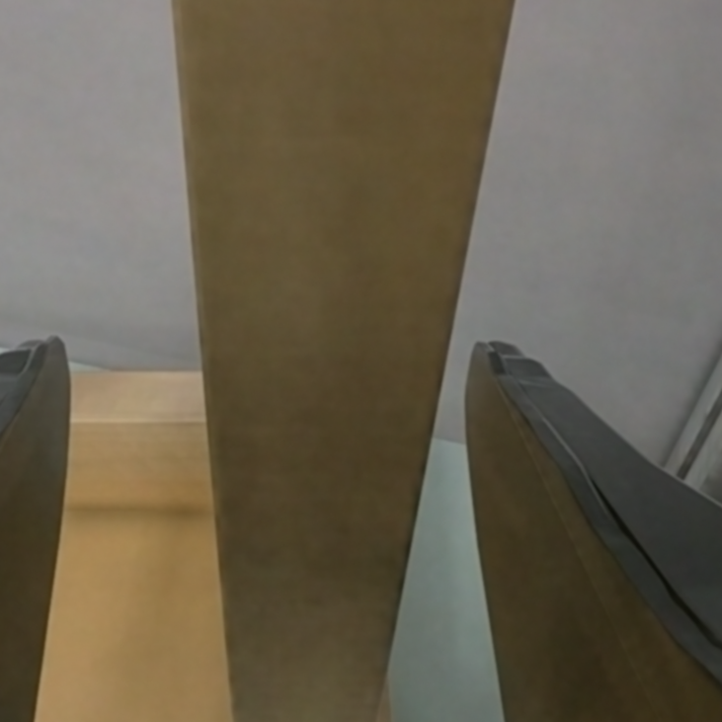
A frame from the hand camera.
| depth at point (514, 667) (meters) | 0.127 |
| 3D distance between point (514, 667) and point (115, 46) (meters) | 0.193 |
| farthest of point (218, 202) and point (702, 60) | point (702, 60) |
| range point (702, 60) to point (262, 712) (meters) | 0.168 |
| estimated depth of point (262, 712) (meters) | 0.131 |
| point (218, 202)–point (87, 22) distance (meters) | 0.224 |
